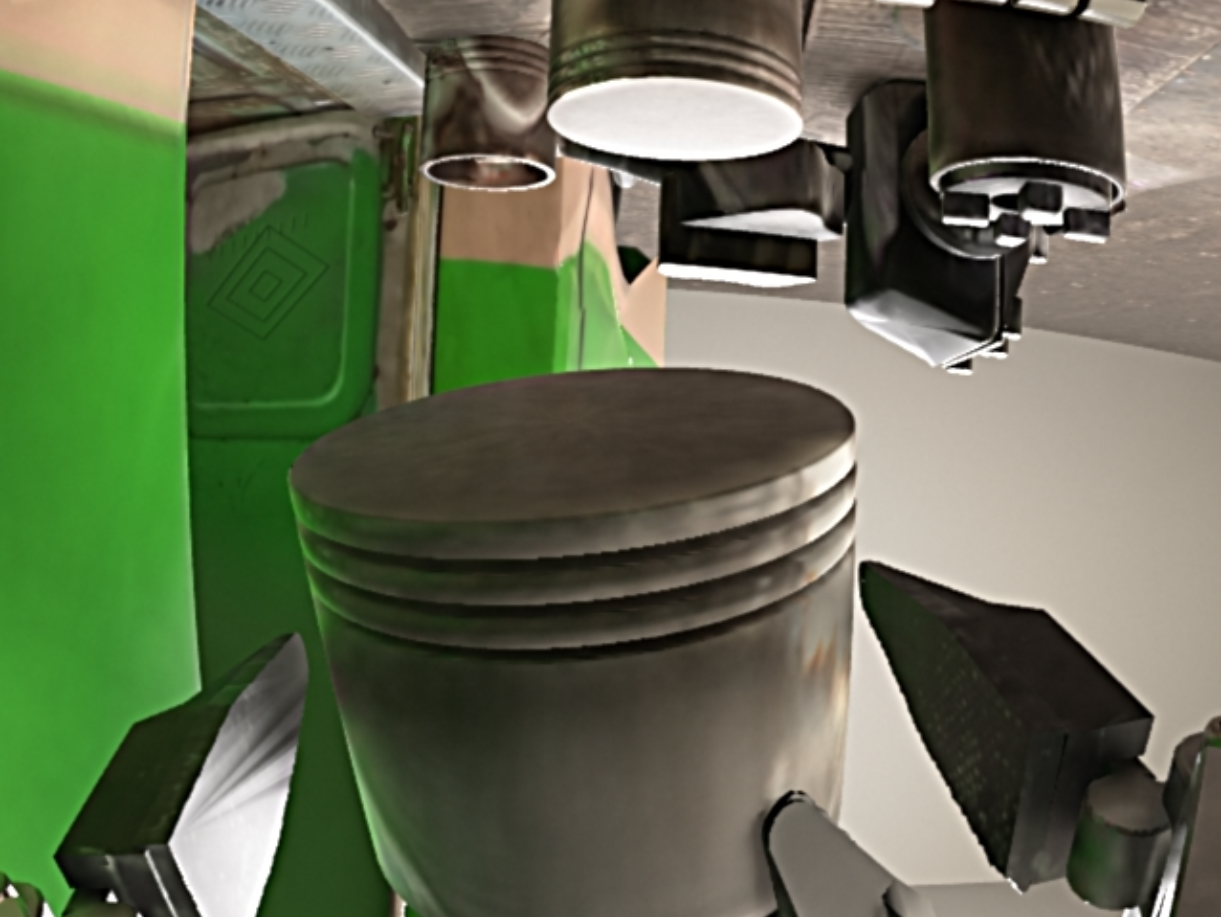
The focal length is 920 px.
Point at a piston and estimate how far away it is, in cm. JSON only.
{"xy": [569, 533], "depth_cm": 8.8}
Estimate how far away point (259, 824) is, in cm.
10.6
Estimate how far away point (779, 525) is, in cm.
9.6
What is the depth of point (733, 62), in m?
0.212
